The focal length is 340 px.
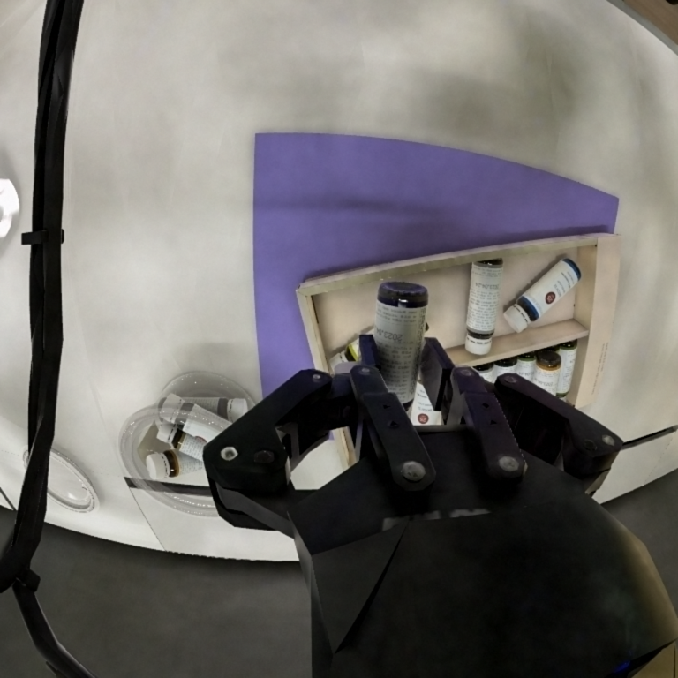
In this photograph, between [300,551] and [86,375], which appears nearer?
[300,551]

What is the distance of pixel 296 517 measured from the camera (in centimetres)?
7.0

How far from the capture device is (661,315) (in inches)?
11.54

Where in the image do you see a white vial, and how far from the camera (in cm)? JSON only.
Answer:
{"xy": [482, 269], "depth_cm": 22.9}

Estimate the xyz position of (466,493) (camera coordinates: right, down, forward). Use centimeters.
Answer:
(3.2, 3.9, 7.5)

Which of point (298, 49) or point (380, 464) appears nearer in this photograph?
point (380, 464)

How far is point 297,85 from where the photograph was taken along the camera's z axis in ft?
0.608

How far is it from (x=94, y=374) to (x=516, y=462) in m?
0.337

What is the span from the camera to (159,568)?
0.389 metres

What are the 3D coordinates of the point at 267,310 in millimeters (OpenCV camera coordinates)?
(-54, -22, 253)

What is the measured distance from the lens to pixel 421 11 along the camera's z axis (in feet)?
0.530

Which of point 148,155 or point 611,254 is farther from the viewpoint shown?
point 611,254

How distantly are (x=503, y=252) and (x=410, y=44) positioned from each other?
0.169m

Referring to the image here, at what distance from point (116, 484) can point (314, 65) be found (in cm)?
47.2

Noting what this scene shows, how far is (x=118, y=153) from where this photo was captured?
0.189 metres

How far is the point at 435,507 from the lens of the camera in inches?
2.83

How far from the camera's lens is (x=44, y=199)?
0.200ft

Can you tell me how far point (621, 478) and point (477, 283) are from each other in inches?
21.81
